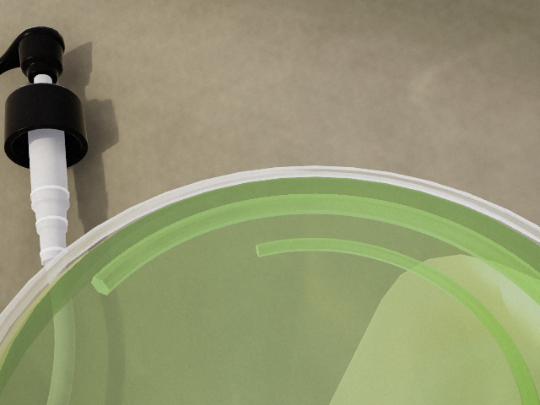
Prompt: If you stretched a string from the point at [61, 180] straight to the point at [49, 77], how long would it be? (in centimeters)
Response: 5.3

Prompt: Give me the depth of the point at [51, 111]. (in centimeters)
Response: 21.2

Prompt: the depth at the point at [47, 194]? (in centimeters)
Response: 20.3

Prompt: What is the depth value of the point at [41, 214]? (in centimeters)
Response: 20.1

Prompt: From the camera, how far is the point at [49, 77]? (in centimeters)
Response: 23.5

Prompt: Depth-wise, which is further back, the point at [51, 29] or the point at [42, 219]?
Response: point at [51, 29]

